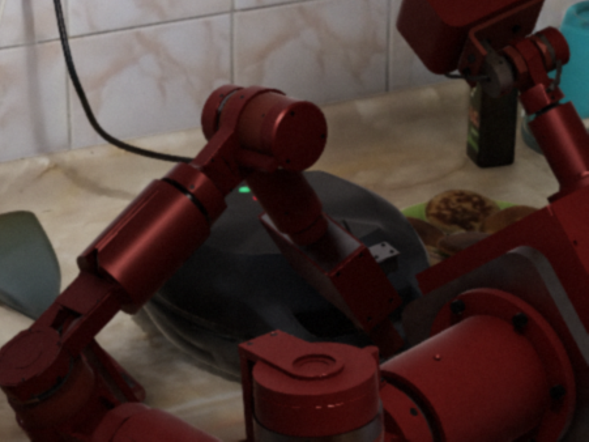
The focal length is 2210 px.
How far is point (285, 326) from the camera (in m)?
2.042
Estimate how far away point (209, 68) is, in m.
2.533
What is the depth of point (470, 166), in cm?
259.1
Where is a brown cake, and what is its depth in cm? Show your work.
Location: (445, 207)
Opposite edges: (425, 215), (498, 205)
Apparent size = sqrt((498 - 425)**2 + (215 - 205)**2) = 74 px
Real size ~ 8.4 cm
Depth = focal length * real size / apparent size = 2210 * 8.4 / 74 = 250.9 cm
